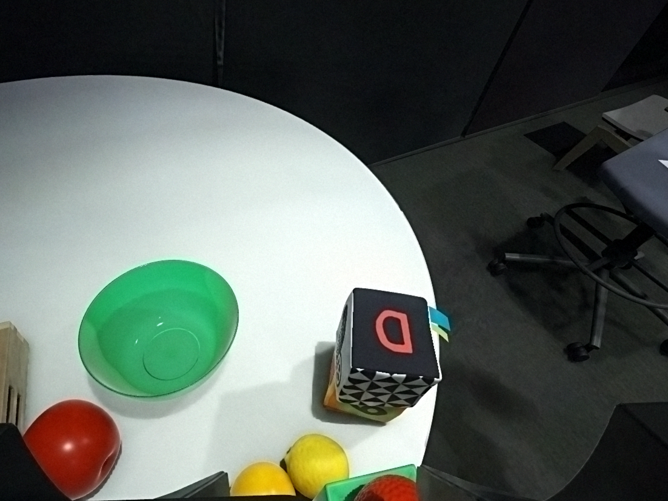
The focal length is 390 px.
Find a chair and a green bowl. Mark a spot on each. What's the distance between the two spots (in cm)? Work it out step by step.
Chair: at (636, 177), depth ≈ 120.7 cm
Green bowl: at (178, 331), depth ≈ 47.0 cm
Offset in the image plane ≈ 119.4 cm
Depth offset = 120.7 − 47.0 = 73.7 cm
Distance = √(offset in the image plane² + depth offset²) = √(119.4² + 73.7²) = 140.3 cm
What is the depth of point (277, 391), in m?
0.443
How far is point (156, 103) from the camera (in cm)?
80.8
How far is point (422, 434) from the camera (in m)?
0.435
